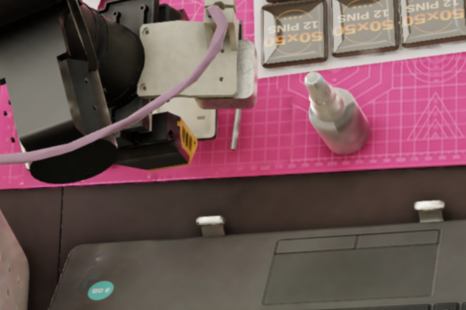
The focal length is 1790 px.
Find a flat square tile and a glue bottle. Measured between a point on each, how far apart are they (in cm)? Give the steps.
Flat square tile: pixel (293, 21), depth ≈ 131.6 cm
Glue bottle: pixel (356, 134), depth ≈ 125.7 cm
Offset across the image ≈ 9.4 cm
Depth offset = 131.6 − 125.7 = 5.9 cm
Straight-line distance = √(offset across the image² + depth offset²) = √(9.4² + 5.9²) = 11.1 cm
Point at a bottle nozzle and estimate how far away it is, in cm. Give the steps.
Position in the image: (315, 81)
Edges: (310, 103), (335, 89)
Span in pixels = √((335 − 310)² + (103 − 89)²) = 29 px
Physical span ≈ 1.9 cm
Distance from the camera = focal length × physical span / span in pixels = 1790 × 1.9 / 29 = 117.3 cm
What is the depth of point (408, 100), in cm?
127.8
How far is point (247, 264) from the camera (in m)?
1.25
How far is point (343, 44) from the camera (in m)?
1.30
